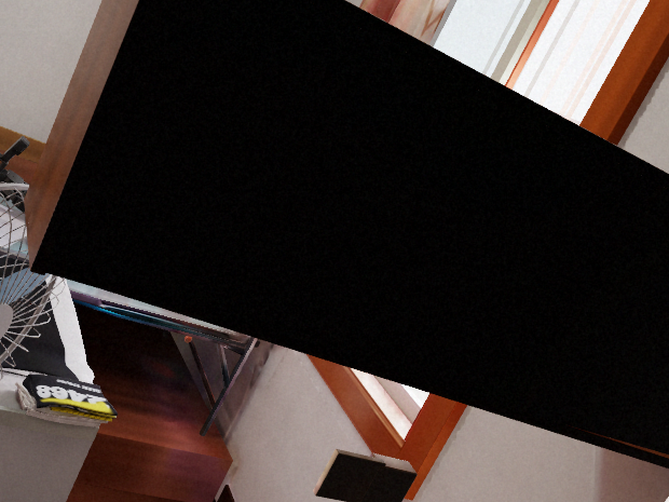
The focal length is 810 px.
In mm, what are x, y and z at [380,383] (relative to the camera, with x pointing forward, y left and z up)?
(2433, -137, -400)

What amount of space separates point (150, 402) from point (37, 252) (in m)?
2.212

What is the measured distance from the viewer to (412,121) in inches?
39.47

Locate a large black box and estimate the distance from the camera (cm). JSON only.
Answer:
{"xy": [565, 270], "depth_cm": 118.9}

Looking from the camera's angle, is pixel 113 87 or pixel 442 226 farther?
pixel 442 226

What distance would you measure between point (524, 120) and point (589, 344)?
40.4cm

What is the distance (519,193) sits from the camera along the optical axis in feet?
3.626

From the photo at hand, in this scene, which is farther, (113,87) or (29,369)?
(29,369)

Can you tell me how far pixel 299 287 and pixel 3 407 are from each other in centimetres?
85.7

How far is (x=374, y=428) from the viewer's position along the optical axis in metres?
2.245

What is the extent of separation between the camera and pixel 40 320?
6.532 feet

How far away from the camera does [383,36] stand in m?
0.945

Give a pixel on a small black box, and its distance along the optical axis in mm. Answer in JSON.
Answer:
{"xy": [379, 484], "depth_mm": 1218}

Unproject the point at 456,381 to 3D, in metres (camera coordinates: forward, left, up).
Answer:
(1.198, -0.180, -0.193)

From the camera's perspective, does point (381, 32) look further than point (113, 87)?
Yes

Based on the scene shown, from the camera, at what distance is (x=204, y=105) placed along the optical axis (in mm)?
898

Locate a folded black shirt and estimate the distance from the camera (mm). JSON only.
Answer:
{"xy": [86, 395], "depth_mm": 1677}

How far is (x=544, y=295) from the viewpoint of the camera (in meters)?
1.193

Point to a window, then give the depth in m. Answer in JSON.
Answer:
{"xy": [529, 44], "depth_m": 2.422}

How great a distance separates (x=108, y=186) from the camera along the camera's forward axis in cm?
89.4

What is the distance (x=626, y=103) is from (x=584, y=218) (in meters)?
0.793
